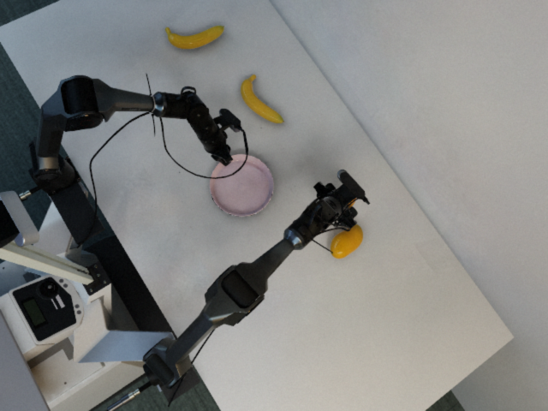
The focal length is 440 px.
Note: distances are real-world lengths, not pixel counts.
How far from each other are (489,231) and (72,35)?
51.96 inches

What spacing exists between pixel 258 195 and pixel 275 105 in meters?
0.30

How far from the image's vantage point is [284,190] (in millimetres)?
1287

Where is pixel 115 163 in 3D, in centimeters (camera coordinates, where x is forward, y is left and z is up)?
(125.3, 45.6, 11.9)

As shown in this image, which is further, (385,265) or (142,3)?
(142,3)

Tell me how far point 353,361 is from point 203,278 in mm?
467

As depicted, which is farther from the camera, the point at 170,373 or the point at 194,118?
the point at 194,118

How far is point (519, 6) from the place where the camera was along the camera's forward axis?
71.0cm

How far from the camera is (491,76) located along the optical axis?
2.728 ft

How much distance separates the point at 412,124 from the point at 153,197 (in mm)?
733

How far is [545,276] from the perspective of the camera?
1002 mm

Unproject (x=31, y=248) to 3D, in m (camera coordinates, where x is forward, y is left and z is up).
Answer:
(0.786, 0.438, -0.078)

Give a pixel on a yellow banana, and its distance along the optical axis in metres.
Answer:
[190,40], 1.334 metres

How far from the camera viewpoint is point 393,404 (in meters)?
1.17

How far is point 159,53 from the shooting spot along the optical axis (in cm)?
135.3

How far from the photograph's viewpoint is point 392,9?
0.97 meters

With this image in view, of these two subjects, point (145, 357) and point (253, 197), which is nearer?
point (145, 357)

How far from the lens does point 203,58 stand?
4.477ft
